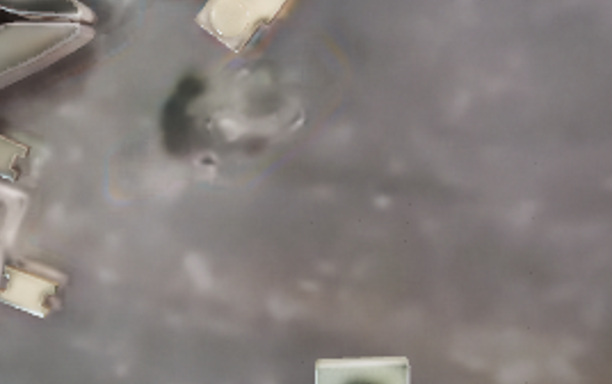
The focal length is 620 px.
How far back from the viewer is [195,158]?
122 millimetres

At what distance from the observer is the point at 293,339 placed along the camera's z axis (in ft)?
0.41

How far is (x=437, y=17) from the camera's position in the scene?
11.1 cm

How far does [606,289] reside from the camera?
4.64 inches

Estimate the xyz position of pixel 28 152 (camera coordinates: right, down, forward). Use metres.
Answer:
(-0.052, -0.008, 0.123)

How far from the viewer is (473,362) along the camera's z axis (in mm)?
124

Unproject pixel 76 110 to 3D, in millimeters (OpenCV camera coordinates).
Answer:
(-44, -16, 122)

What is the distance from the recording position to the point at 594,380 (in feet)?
0.40

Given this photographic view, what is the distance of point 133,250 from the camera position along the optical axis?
4.98 inches

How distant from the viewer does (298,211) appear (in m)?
0.12

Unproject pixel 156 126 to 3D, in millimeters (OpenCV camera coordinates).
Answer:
(-28, -13, 121)

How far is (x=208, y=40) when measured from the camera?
11.7cm
